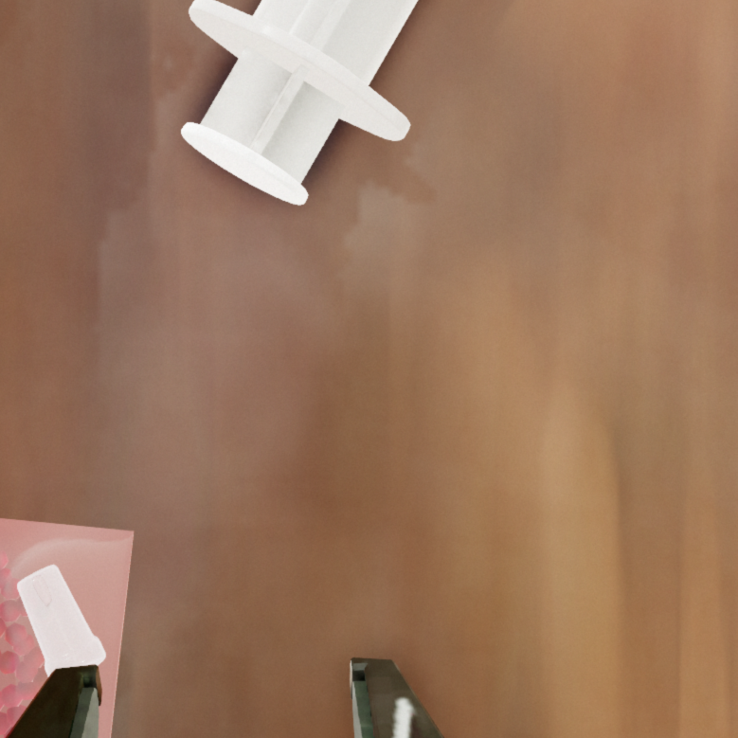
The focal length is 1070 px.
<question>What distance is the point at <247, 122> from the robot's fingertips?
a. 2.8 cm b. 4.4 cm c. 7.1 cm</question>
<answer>c</answer>
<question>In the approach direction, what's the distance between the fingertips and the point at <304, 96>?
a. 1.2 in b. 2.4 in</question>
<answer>b</answer>
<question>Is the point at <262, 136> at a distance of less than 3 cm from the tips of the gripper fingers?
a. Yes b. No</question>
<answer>b</answer>
